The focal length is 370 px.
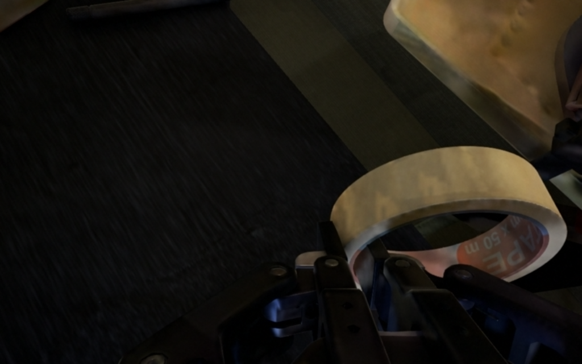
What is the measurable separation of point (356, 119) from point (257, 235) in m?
0.988

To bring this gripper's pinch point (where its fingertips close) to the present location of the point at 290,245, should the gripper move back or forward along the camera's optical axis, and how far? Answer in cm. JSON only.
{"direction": "forward", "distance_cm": 4.9}

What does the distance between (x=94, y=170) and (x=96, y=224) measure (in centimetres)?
3.4

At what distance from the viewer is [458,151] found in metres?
0.135

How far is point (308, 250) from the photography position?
0.724 feet

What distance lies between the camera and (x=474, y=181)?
0.126 m

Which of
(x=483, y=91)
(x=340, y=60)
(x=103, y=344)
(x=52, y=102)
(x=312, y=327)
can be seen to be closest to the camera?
(x=312, y=327)

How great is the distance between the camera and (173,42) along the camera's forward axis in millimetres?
264

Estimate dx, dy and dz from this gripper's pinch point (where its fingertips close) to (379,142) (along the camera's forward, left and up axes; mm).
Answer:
(963, -248, 149)

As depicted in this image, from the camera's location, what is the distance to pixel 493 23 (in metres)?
0.313

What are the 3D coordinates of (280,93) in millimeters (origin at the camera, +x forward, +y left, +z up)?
(262, 7, 63)

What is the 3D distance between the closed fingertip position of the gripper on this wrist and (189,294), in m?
0.091

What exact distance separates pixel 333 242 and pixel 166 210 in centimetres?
11.5

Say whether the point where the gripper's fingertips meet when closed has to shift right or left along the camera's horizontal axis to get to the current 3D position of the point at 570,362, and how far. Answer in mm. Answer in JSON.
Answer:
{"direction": "right", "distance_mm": 47}

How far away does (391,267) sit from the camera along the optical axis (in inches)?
4.83

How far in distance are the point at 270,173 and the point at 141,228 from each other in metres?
0.084

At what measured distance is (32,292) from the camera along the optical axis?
0.620 ft

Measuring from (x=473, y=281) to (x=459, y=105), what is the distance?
1.271 metres

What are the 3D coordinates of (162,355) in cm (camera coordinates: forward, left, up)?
(8.3, 2.9, -3.9)

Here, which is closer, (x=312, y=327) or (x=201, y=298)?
(x=312, y=327)

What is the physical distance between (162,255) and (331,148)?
0.415ft

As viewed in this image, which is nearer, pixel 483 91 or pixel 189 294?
pixel 189 294

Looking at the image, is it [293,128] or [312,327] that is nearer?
[312,327]

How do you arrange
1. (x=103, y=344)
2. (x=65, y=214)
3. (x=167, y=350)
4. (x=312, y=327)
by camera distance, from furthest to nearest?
(x=65, y=214) > (x=103, y=344) > (x=312, y=327) > (x=167, y=350)

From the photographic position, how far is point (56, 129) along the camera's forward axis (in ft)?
0.738

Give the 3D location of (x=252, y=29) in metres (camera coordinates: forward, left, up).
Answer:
(1.227, 0.130, 0.509)

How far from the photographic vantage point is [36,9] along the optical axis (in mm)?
256
